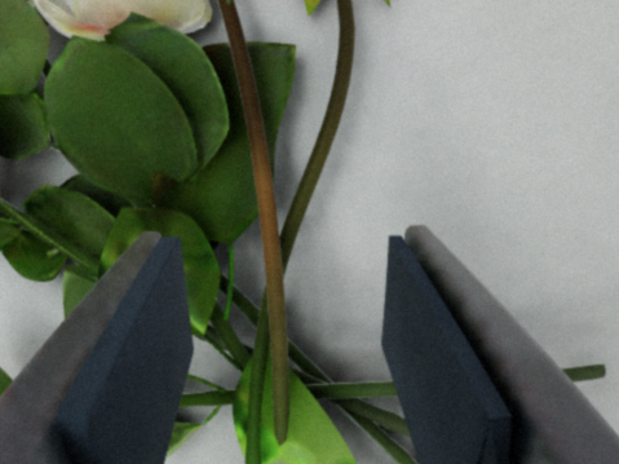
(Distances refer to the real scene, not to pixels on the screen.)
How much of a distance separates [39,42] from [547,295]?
207mm

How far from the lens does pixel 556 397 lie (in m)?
0.04

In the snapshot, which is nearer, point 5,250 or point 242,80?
point 242,80

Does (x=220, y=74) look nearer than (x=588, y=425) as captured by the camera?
No

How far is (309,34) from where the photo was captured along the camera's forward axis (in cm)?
17.3

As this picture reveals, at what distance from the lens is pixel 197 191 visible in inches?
6.14

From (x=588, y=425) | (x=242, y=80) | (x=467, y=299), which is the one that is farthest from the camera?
(x=242, y=80)

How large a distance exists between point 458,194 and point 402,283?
11.2cm

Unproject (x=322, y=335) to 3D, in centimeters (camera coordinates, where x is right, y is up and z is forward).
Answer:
(0.5, -3.8, 17.6)

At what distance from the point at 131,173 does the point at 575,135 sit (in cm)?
16.2

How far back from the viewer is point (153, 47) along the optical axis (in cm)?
15.1

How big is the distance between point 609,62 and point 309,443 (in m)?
0.18

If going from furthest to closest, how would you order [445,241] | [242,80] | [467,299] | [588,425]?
1. [445,241]
2. [242,80]
3. [467,299]
4. [588,425]

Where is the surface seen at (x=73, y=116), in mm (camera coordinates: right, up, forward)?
(-82, 40, 152)

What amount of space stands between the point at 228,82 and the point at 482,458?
147 millimetres

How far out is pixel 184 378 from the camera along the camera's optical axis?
7.1 cm

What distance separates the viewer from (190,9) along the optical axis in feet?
0.52

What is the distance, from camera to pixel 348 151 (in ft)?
0.57

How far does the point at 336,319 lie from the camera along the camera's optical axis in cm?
17.5

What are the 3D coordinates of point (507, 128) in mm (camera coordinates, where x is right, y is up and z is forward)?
(73, 37, 166)

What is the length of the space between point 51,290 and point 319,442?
0.13 meters

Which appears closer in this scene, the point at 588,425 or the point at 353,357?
the point at 588,425

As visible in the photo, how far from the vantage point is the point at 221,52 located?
0.16 meters
